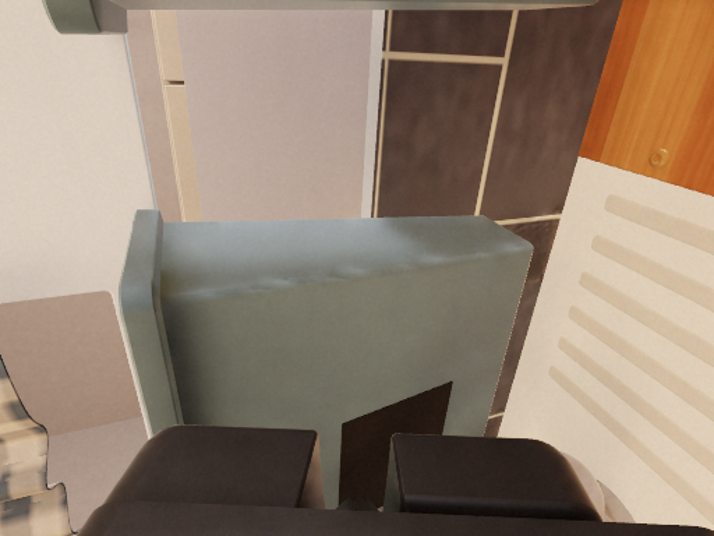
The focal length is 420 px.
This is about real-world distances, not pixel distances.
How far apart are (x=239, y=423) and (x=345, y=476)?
5.7 centimetres

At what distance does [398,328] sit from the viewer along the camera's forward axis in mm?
137

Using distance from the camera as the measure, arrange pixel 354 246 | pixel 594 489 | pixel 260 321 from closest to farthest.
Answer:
pixel 260 321 < pixel 354 246 < pixel 594 489

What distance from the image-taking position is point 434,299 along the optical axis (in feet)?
0.457

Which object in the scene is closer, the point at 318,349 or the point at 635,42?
the point at 318,349

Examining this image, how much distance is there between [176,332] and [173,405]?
18mm

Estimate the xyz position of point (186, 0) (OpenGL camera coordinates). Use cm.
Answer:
(-3.3, 5.1, -8.1)

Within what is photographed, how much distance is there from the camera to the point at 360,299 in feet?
0.405

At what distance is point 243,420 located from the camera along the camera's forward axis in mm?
122

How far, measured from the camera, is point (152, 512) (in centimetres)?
3.8

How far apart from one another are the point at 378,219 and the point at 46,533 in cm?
16.3

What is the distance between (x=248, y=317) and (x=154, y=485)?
0.219ft

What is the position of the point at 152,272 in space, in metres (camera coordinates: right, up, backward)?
(-0.046, -0.001, -0.094)

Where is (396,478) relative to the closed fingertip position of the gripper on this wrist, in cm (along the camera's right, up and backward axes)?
(0.4, 6.1, 10.2)

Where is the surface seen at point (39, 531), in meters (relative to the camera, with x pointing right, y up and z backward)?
(-0.112, -0.093, -0.150)

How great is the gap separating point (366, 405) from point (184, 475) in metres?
0.108

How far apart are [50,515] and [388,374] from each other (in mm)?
132

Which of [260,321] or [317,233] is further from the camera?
[317,233]

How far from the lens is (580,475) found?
15.9 centimetres

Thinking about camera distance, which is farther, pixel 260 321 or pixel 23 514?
pixel 23 514

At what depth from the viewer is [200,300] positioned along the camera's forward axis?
0.325 feet

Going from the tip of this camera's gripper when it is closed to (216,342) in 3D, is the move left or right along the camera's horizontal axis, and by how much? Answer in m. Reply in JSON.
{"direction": "left", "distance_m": 0.035}

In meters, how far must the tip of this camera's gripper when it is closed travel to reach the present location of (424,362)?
0.055

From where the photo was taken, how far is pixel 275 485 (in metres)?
0.042

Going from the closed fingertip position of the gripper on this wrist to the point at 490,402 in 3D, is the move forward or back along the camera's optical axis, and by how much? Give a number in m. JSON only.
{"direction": "forward", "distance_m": 0.041}

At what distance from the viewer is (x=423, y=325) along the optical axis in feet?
0.467

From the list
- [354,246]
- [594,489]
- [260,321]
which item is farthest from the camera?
[594,489]
